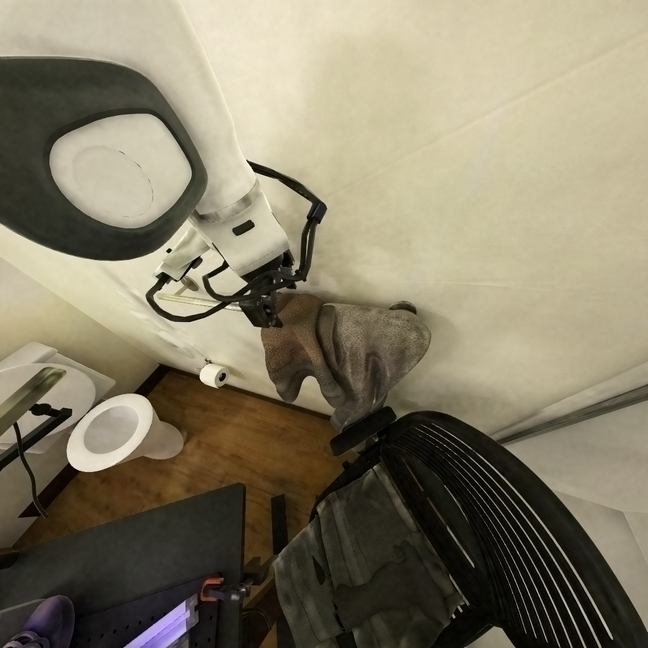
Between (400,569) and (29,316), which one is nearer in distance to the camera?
(400,569)

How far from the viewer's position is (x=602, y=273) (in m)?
0.263

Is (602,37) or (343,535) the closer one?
(602,37)

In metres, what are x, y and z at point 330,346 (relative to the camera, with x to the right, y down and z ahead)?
(0.013, 0.043, 0.372)

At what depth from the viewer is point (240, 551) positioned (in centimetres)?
46.8

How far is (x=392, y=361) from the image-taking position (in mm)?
394

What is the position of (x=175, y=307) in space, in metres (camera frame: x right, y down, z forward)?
(-0.571, -0.065, 0.750)

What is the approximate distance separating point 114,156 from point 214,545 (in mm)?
755

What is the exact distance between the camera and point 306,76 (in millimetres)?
214

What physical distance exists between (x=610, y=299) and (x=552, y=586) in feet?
1.726

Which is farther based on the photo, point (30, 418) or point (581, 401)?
point (30, 418)

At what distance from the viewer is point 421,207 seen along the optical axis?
27.1 cm

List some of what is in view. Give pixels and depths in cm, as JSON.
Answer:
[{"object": "black chair", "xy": [600, 579], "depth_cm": 30.6}, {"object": "small towel", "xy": [299, 357], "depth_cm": 46.4}, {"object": "large grey towel", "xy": [394, 612], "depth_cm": 54.0}, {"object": "toilet roll", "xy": [212, 372], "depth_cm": 104.2}]

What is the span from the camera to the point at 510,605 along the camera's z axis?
42.6 cm

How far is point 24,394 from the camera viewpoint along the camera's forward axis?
43.5 cm

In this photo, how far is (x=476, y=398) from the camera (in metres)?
0.583

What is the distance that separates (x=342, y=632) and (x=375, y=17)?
1129 mm

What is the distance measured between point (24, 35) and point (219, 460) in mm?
1630
